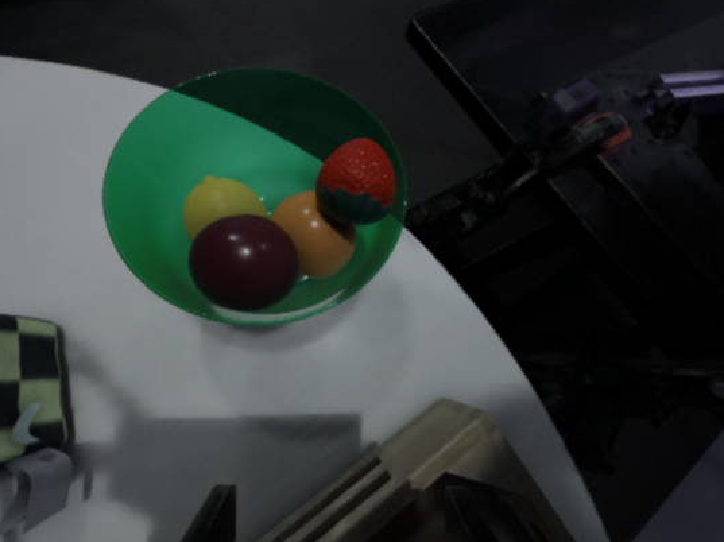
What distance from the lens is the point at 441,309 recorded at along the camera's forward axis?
0.220 meters

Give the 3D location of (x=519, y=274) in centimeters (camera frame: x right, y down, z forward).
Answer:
(63.7, 1.5, 115.5)

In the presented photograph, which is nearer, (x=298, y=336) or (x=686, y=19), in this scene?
(x=298, y=336)

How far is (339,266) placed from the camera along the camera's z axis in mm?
170

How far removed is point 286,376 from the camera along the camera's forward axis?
0.179m

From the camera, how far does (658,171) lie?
0.823 ft

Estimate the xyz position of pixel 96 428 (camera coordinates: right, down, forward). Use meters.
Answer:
(-0.169, 0.099, 0.145)

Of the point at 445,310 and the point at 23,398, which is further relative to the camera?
the point at 445,310

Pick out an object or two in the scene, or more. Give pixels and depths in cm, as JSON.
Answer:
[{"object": "red toy strawberry", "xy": [341, 190], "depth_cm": 13.0}, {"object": "dark fruit", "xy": [259, 277], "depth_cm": 11.3}]

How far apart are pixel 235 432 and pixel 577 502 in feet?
0.798

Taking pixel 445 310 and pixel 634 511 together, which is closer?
pixel 445 310

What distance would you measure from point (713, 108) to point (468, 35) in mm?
239

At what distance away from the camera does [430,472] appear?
0.440 feet

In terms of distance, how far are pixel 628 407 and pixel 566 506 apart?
110mm

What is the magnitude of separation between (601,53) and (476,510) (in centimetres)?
44.6

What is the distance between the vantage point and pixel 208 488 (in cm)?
15.0

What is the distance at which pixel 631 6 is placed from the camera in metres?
0.357

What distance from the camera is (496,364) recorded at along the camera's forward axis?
0.216m
